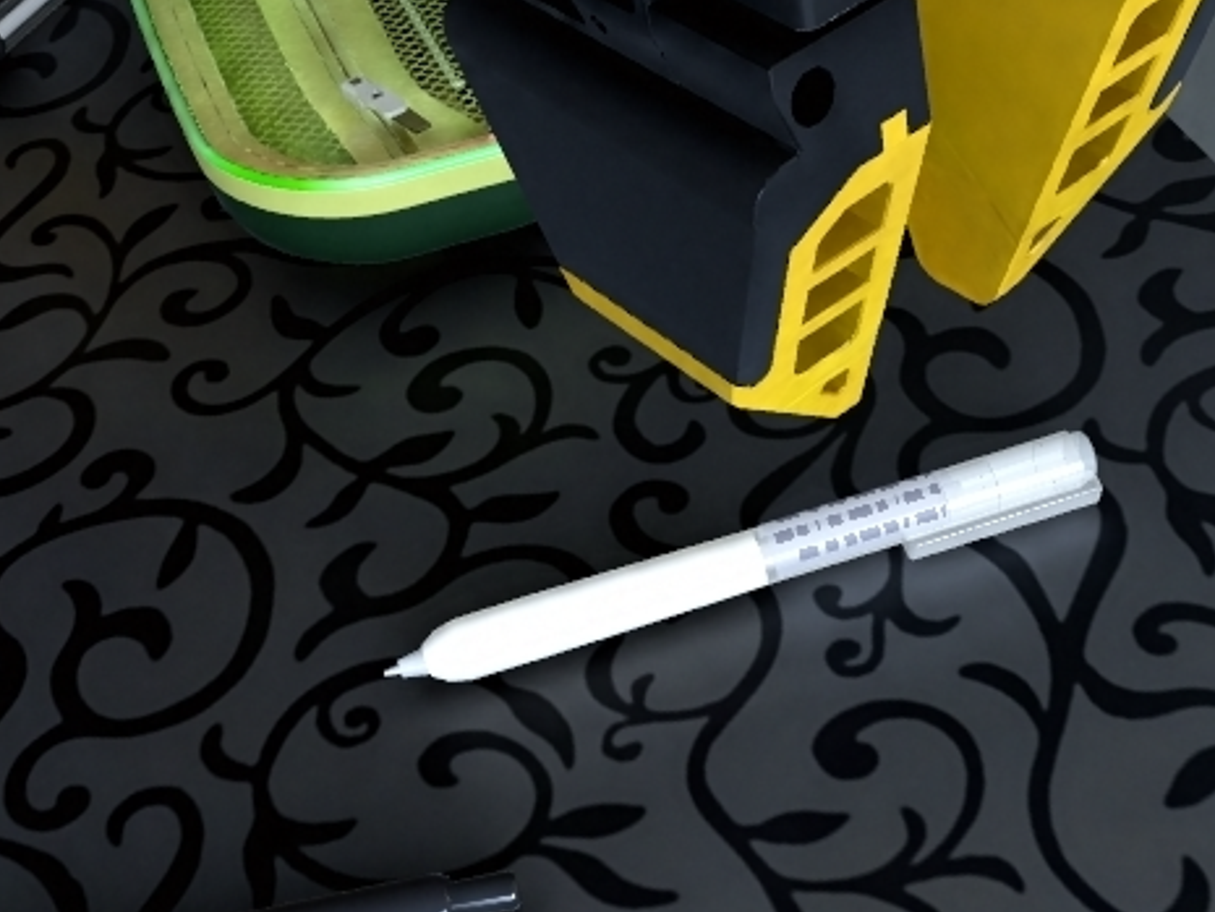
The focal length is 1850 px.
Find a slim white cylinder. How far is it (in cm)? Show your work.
Position in the image: (636, 597)
Opposite edges: (391, 676), (1096, 462)
Apparent span = sqrt((1096 - 391)**2 + (676 - 462)**2) = 737 px
True span ~ 13.8 cm
Distance from the camera = focal length * true span / apparent span = 1850 * 13.8 / 737 = 34.6 cm
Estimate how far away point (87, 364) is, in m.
0.428
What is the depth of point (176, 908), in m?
0.321
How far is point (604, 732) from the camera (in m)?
0.334
